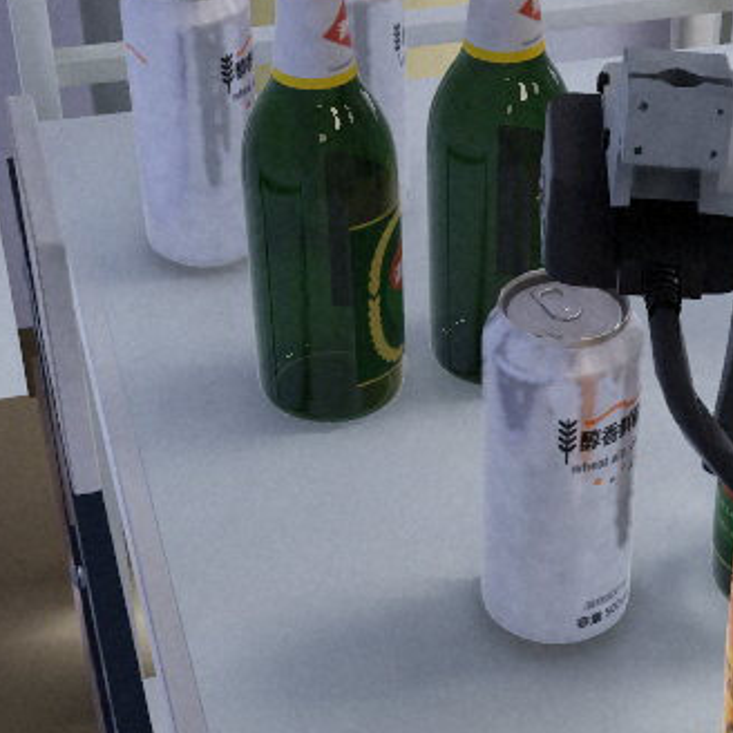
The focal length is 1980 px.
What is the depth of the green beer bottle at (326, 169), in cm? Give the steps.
Real size ≈ 7.3 cm
Edge pixels: (241, 174), (397, 166)
Size in pixels = √((397 - 241)² + (174 - 166)²) = 156 px
Depth = focal length × real size / size in pixels = 1980 × 7.3 / 156 = 92.7 cm
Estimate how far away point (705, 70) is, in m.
0.363
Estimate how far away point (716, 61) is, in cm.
36.6
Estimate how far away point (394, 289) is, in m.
0.975
